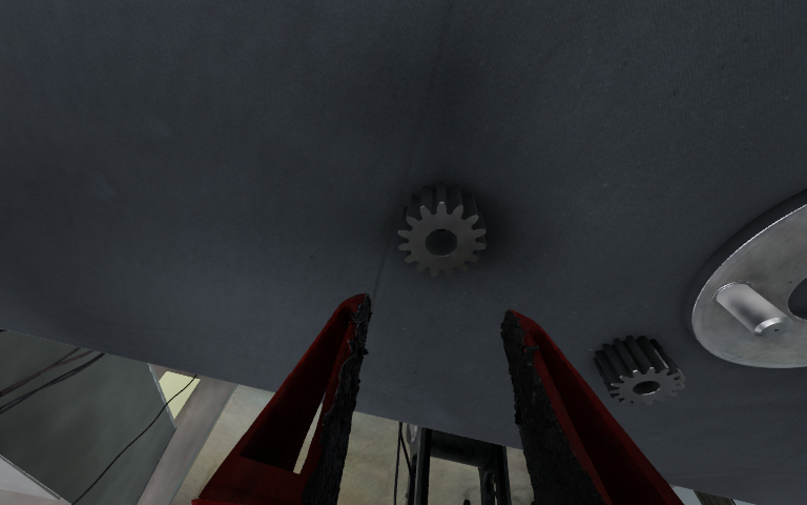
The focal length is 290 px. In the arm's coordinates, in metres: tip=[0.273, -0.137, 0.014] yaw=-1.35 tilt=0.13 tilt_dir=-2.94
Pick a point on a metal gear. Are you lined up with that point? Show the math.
Metal gear: pixel (471, 239)
Going straight down, the gripper lands at: (436, 219)
Offset right in the image ≈ 0.016 m
Offset up in the image ≈ 0.005 m (measured parallel to the ground, though from here the point appears below the landing spot)
Image right, in the arm's axes = (cos(yaw), sin(yaw)) = (cos(-1.35), sin(-1.35)) = (0.219, -0.976)
Image up, in the arm's axes = (-sin(yaw), cos(yaw)) = (0.976, 0.219)
Move = offset right × image right + offset up × image up = 0.016 × (0.219, -0.976) + 0.005 × (0.976, 0.219) = (0.008, -0.015) m
New position = tip + move = (0.273, -0.137) + (0.008, -0.015) = (0.281, -0.152) m
Distance to move = √(0.008² + (-0.015)²) = 0.017 m
Lined up (within 0.02 m)? 0.017 < 0.02, so yes
